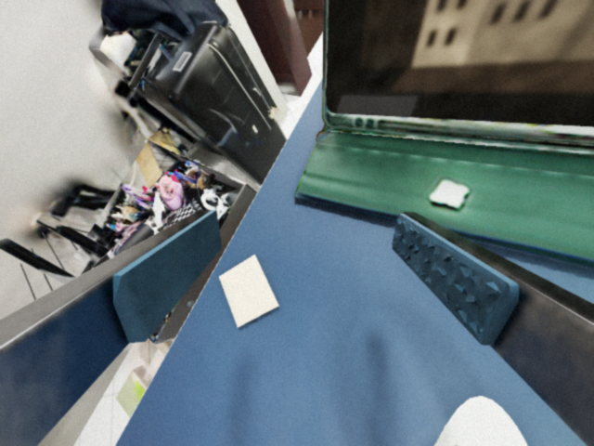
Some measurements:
Looking at this photo, what's the depth of point [71, 140]? Tell me briefly.
Around 0.810 m.

Point [289, 406] nearer to the lens than point [134, 439]?
yes

Is point [386, 286] or is point [248, 57] the farther one from the camera? Tell me briefly.
Point [248, 57].

